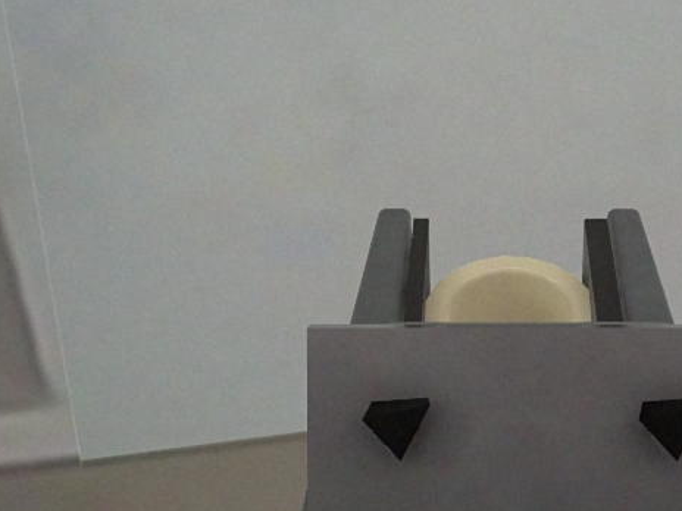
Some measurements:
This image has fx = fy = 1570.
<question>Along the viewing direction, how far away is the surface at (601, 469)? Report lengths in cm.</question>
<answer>9.2 cm</answer>
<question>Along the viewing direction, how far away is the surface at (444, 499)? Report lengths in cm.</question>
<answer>9.3 cm</answer>
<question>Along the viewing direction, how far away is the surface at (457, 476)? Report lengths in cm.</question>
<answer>9.3 cm</answer>
